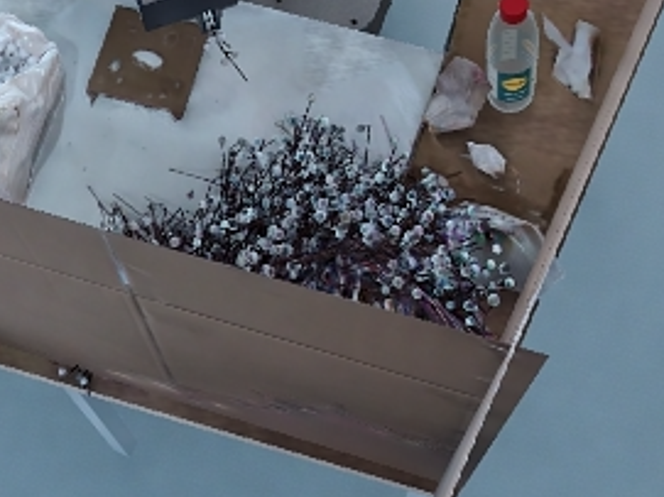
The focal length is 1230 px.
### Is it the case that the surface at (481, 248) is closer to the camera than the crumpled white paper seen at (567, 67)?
yes

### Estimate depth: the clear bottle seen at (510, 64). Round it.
1.6 metres

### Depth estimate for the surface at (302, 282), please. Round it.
1.5 metres

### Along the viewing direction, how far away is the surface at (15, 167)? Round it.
1.6 metres

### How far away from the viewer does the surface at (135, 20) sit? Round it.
1.8 metres

